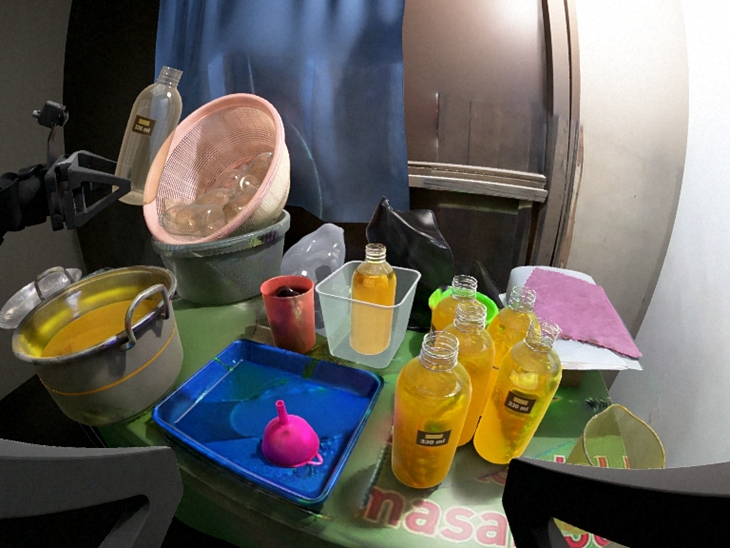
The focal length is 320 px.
Q1. Which is closer to the camera if you compare the clear square plastic container near 354,334 and pixel 358,178?
A1. The clear square plastic container near 354,334, by the look of it.

Q2. Which is closer to the camera if you compare the blue plastic tray near 220,415 and pixel 117,202?
A2. The blue plastic tray near 220,415, by the look of it.

Q3. Which is closer to the camera if you compare pixel 148,536 and the juice bottle near 418,387?
A3. Pixel 148,536, by the look of it.

Q4. Which is closer to the camera if you compare pixel 64,336 and pixel 293,99?
A4. Pixel 64,336, by the look of it.

Q5. Which is closer to the camera if you compare pixel 370,386 and pixel 308,161?
A5. Pixel 370,386, by the look of it.

